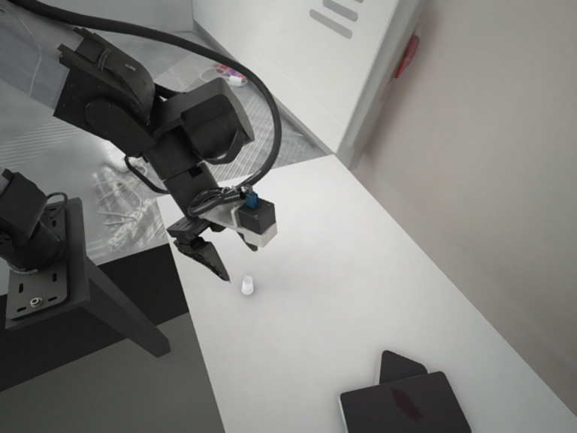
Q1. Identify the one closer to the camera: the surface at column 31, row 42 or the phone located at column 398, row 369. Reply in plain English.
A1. Between the surface at column 31, row 42 and the phone located at column 398, row 369, the lens is nearest to the surface at column 31, row 42.

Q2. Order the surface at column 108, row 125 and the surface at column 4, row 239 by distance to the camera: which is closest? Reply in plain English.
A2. For the surface at column 108, row 125 versus the surface at column 4, row 239, closer to the camera is the surface at column 108, row 125.

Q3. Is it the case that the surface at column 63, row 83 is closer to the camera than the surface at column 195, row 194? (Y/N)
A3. Y

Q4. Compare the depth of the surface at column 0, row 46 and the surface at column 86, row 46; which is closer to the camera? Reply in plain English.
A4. Looking at the surface at column 0, row 46 and the surface at column 86, row 46, what sits nearer the lens is the surface at column 0, row 46.

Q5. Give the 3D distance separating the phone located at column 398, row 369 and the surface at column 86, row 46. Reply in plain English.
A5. distance from the phone located at column 398, row 369 to the surface at column 86, row 46 is roughly 20.6 inches

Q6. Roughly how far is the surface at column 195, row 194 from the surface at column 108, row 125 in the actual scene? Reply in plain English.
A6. Straight-line distance, the surface at column 195, row 194 to the surface at column 108, row 125: 4.2 inches.

